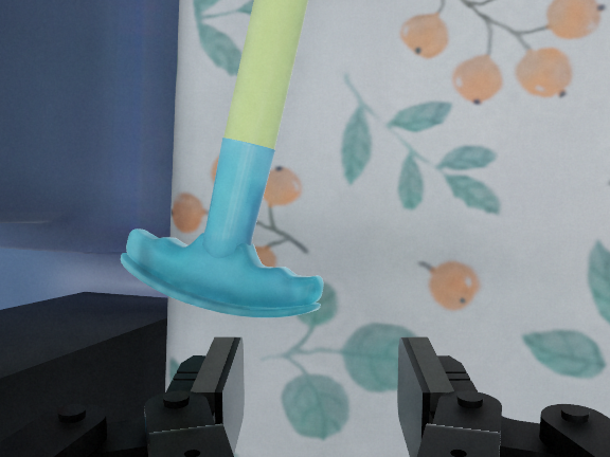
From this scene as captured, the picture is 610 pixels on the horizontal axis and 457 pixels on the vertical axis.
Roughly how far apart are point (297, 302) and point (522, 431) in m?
0.115

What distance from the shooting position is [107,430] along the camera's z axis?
0.143 meters

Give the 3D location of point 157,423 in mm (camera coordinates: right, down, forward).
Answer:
(-27, 35, 135)

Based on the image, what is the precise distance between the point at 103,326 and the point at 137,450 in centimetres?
46.1

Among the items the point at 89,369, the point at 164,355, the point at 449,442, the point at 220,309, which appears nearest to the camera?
the point at 449,442

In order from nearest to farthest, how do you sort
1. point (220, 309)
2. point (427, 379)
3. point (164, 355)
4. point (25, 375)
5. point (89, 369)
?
point (427, 379) → point (220, 309) → point (25, 375) → point (89, 369) → point (164, 355)

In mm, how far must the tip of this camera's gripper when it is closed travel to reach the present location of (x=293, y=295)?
66

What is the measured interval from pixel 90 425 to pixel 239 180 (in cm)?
12.9

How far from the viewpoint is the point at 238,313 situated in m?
0.248

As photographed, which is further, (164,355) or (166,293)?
(164,355)

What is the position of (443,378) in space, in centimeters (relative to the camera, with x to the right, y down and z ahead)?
(2.9, 3.2, 15.7)

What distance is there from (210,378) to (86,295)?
62.3cm

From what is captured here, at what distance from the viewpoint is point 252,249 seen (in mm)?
260

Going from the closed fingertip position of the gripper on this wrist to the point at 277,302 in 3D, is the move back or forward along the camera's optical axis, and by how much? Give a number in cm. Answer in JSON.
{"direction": "forward", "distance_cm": 6.5}

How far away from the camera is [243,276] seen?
0.827ft

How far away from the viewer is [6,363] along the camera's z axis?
44.1 cm

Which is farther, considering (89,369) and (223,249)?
(89,369)

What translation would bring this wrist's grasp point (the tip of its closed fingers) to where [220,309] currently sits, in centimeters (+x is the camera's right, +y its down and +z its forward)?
(-3.2, -1.1, 6.6)

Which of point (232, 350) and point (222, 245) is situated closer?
point (232, 350)

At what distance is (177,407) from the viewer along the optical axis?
0.141 meters

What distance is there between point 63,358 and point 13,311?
0.187 m

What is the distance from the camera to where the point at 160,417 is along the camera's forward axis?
0.137 m

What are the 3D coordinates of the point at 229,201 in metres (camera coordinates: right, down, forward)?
(-0.026, -0.009, 0.252)

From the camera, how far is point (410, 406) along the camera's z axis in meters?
0.167

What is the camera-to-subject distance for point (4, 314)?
612 mm

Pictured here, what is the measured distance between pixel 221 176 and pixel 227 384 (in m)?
0.109

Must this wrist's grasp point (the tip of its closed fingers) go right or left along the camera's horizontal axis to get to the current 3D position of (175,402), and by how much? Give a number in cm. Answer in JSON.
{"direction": "left", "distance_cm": 2.9}
